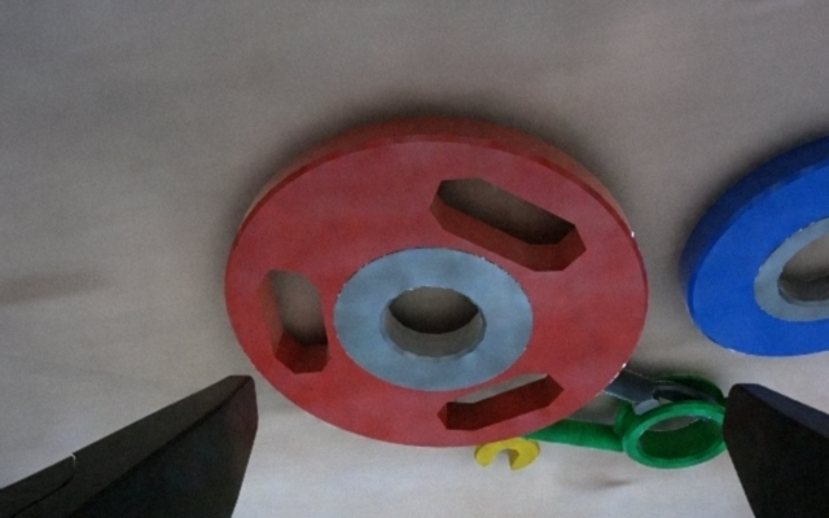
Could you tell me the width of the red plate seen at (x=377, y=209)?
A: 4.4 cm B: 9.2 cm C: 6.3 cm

B

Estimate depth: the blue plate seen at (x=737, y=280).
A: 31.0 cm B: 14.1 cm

B

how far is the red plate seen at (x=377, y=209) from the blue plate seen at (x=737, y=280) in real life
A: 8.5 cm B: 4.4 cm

A

